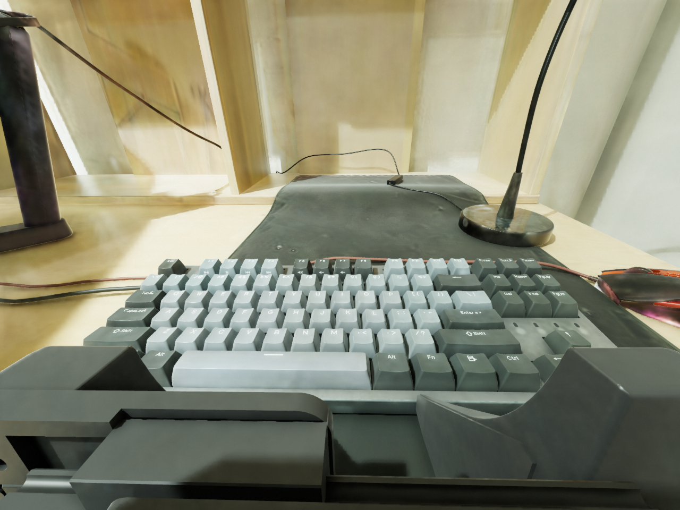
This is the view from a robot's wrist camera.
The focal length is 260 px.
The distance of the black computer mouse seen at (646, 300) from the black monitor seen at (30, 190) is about 71.6 centimeters.
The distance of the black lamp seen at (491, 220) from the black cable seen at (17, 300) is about 55.4 centimeters.
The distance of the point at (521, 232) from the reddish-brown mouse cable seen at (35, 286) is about 56.8 centimeters.
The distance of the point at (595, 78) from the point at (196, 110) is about 101.9 centimeters.
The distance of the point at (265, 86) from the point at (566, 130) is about 82.5 centimeters.
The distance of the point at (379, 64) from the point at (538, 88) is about 42.1 centimeters.
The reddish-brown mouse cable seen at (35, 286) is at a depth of 28.4 centimeters.
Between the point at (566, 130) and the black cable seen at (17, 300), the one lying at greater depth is the point at (566, 130).
